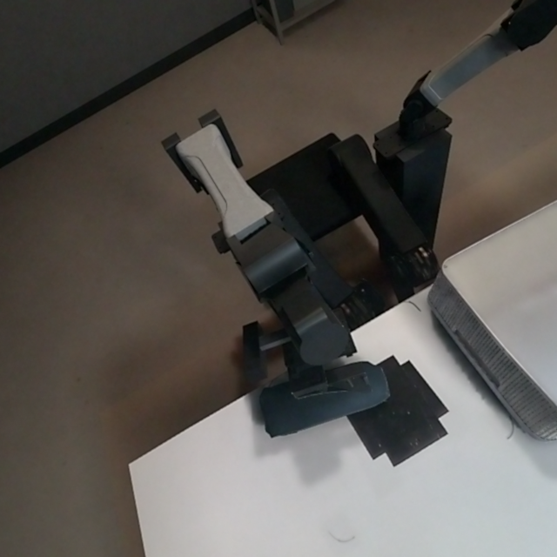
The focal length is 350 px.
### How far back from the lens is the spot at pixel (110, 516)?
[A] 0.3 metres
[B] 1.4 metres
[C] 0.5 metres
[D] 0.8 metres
[B]

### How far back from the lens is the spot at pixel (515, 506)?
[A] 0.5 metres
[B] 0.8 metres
[A]

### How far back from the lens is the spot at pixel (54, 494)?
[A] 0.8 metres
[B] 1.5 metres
[B]

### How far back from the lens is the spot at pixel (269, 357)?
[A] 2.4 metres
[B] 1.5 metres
[B]

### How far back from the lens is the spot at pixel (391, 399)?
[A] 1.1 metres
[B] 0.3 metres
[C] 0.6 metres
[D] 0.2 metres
[C]

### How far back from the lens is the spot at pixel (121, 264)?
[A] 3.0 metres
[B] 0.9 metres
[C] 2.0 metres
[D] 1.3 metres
[C]

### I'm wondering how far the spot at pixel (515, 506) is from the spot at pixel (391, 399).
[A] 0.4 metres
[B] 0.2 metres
[B]

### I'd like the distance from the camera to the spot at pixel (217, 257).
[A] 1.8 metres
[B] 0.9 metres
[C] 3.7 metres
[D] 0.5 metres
[A]

